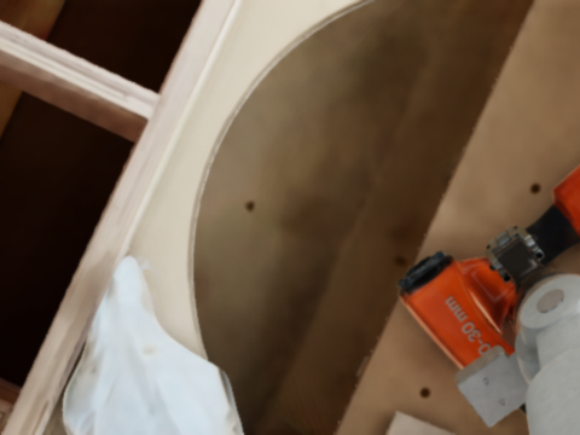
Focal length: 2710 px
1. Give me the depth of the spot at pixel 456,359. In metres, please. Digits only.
2.17
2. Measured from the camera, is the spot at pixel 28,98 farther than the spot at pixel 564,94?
yes
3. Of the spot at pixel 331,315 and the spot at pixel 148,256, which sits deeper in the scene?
spot at pixel 331,315
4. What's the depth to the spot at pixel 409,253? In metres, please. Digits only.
2.38
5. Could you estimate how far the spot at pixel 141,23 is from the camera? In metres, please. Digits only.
2.63
